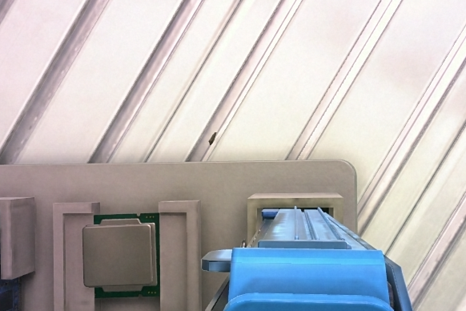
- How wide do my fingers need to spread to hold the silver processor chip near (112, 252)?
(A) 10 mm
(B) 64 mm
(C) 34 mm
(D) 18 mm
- C
